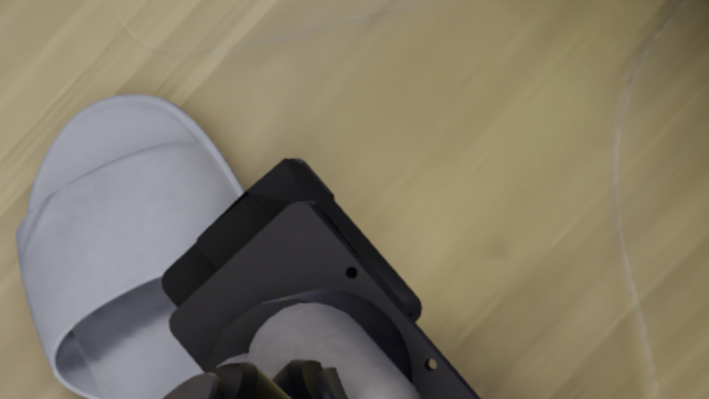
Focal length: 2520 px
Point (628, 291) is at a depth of 39 inches.
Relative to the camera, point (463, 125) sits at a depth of 42 inches.
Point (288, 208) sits 33 inches from the camera.
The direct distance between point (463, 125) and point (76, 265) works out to 7 inches.
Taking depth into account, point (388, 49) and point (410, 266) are 4 inches apart.
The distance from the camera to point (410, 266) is 41 inches.
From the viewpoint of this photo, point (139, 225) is 42 inches away.
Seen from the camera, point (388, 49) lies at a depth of 43 inches.
